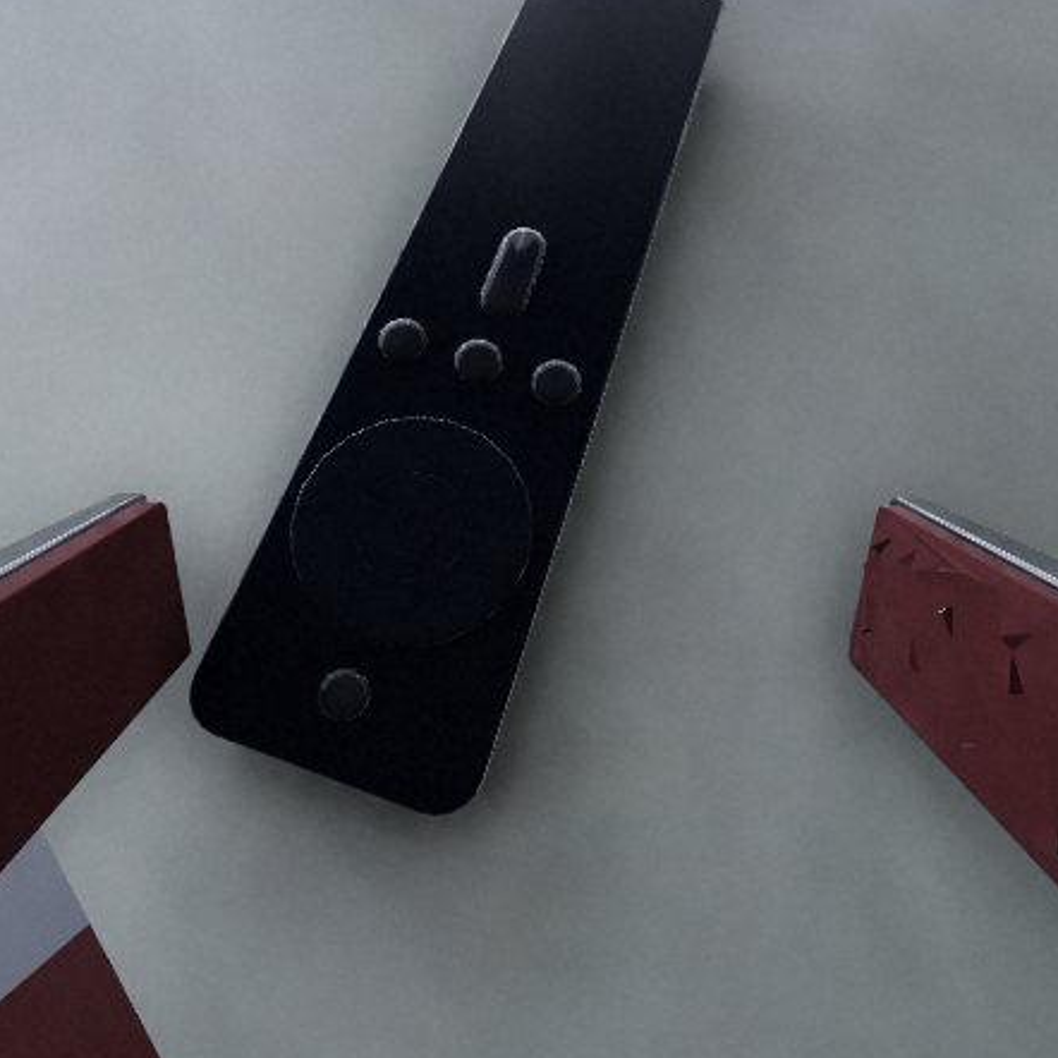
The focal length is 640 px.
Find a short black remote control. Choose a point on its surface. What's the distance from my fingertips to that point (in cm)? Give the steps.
Where the fingertips would meet: pixel (514, 583), depth ≈ 8.0 cm
Short black remote control: pixel (568, 118), depth ≈ 10.8 cm
Forward = object depth - fingertip depth = 10.8 - 8.0 = 2.8 cm
Right of the fingertips ≈ 1.0 cm
Down from the fingertips ≈ -7.5 cm
Total distance = √(forward² + right² + down²) = √(2.8² + 1.0² + (-7.5)²) = 8.1 cm
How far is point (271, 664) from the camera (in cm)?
7.6
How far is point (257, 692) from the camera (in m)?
0.074
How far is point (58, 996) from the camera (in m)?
0.429
